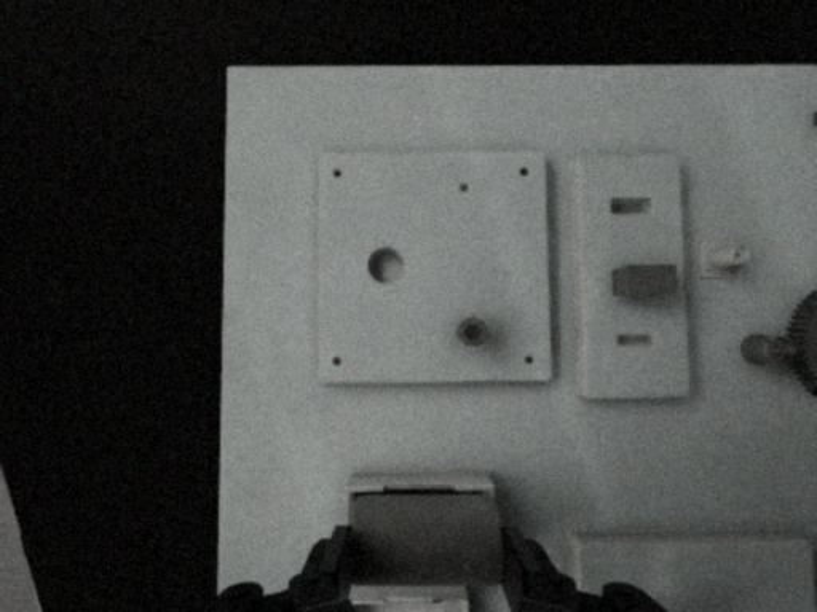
Does the hand's line of travel pass the small grey stepped cylinder at (466, 330) at a distance of 0.04 metres or less?
Answer: No.
What distance separates the grey rectangular block from the camera?
Answer: 0.197 metres.
Shift needed to aim at the grey rectangular block, excluding any forward motion?
Answer: 0.098 metres to the right, then 0.108 metres up.
